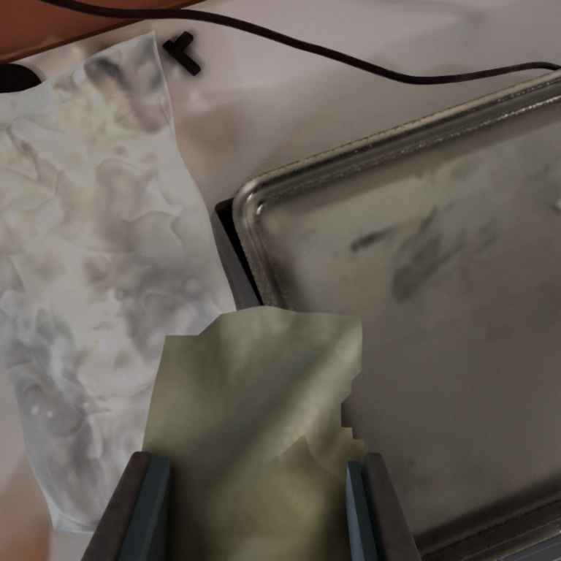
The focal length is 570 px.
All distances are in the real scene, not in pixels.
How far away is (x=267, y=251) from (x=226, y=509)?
0.243 m

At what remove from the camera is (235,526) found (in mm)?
100

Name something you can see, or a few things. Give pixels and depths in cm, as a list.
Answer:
- black cable [119, 13]: 26.7 cm

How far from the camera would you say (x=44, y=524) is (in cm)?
41.4

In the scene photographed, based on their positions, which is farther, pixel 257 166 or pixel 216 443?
pixel 257 166

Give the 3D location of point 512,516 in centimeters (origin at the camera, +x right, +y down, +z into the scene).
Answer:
(12.5, 12.7, 30.5)

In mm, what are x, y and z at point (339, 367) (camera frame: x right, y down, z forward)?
(13, 19, 121)

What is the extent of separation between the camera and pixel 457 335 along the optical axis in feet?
1.074

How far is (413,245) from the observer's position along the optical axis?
0.339 m

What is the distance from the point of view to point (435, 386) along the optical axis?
1.054ft

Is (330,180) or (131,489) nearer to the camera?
(131,489)

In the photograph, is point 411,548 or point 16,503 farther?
point 16,503

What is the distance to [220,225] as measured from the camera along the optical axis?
391 millimetres

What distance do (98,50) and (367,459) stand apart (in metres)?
0.489

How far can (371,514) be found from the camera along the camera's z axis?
0.308 ft

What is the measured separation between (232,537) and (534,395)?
0.269m

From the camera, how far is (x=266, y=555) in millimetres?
97

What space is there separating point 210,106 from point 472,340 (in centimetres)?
29.6
